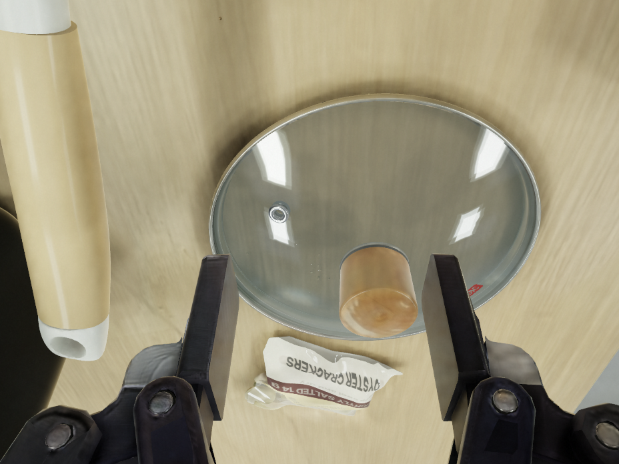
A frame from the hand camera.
What distance separates the spot at (x=16, y=320) from the spot at (x=43, y=33)? [centimeters] Answer in a sentence.
The distance of the spot at (x=16, y=320) from the spot at (x=43, y=33) is about 16.4 cm.
Which lies at a shorter distance from the camera: the spot at (x=281, y=377) or the glass pot lid at (x=372, y=181)? Answer in a sentence.
Between the spot at (x=281, y=377) and the glass pot lid at (x=372, y=181), the lens is nearest to the glass pot lid at (x=372, y=181).
I need to know: is the spot at (x=43, y=33) nearer the camera than the spot at (x=27, y=227) is? Write 1 for yes and 0 for no.
1
